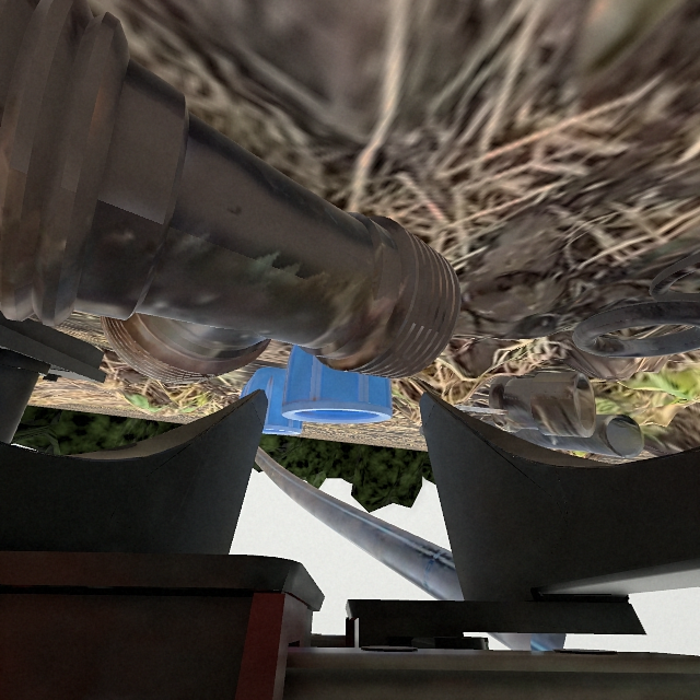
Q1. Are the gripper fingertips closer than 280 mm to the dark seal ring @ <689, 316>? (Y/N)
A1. Y

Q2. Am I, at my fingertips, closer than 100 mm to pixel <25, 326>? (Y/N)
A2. N

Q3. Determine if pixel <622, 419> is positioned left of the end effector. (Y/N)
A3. N

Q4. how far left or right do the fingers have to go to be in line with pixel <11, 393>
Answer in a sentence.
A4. That's 223 mm left.

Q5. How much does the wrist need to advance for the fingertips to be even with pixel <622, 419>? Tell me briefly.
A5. 42 mm along the approach axis.

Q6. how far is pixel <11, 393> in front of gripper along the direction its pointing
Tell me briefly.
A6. About 28 mm, forward only.

